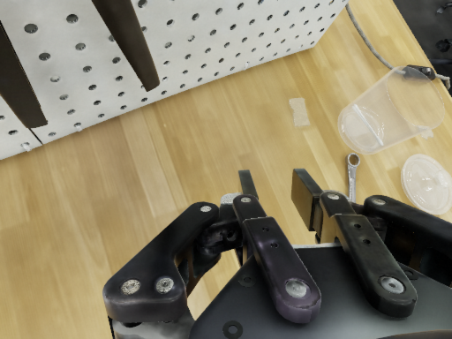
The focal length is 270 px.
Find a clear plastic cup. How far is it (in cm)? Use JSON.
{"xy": [399, 118], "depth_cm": 31.4}
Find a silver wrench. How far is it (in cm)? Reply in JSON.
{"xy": [352, 178], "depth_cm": 37.8}
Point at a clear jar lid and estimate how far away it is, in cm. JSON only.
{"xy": [418, 180], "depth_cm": 39.9}
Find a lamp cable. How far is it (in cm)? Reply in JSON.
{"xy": [354, 23], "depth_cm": 45.4}
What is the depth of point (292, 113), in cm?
39.2
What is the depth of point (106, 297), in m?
0.08
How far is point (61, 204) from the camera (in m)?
0.28
